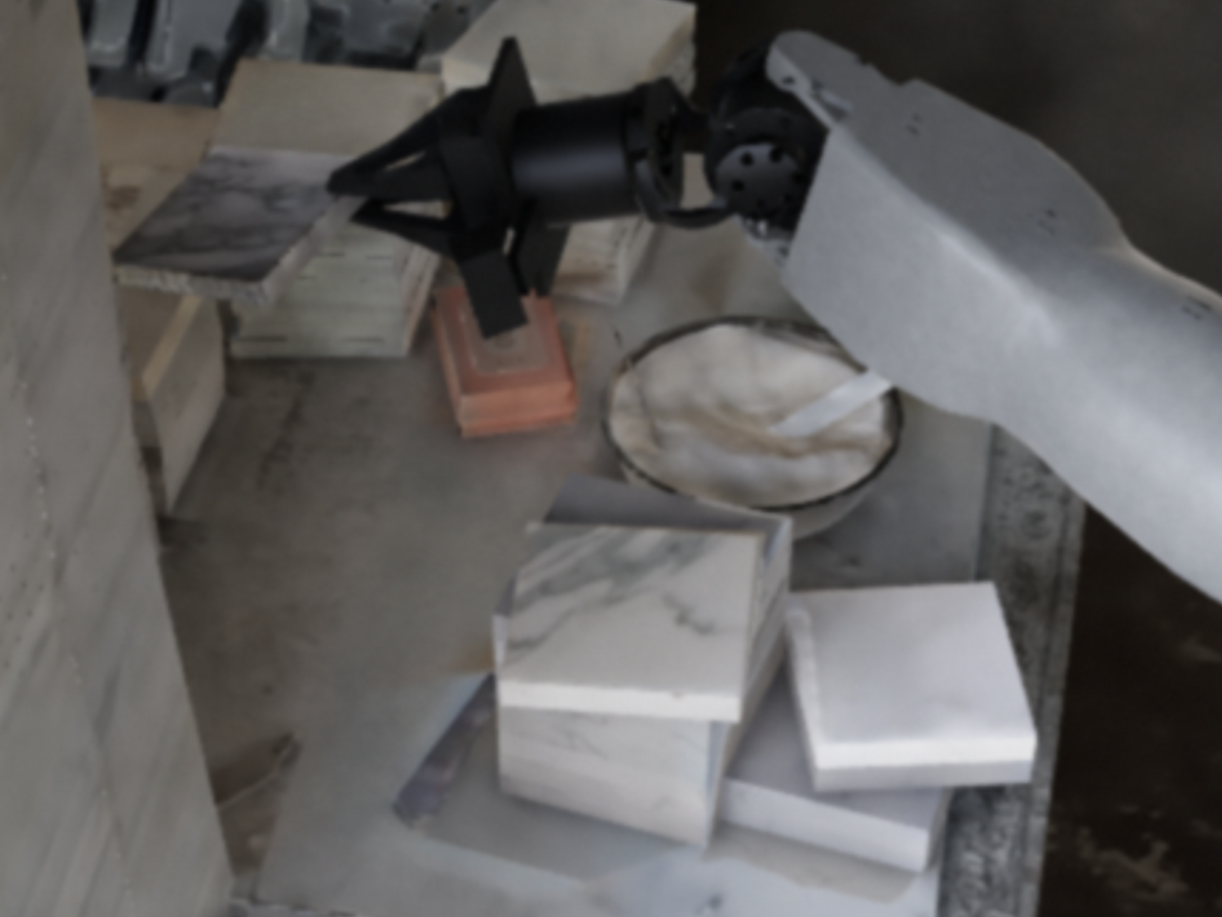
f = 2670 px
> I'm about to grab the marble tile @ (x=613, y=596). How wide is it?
About 102 mm, judging by the image.
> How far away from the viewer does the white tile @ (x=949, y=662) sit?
1206 mm.
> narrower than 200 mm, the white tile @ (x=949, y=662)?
yes
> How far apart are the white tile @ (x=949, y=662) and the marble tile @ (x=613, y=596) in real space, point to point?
Roughly 170 mm.
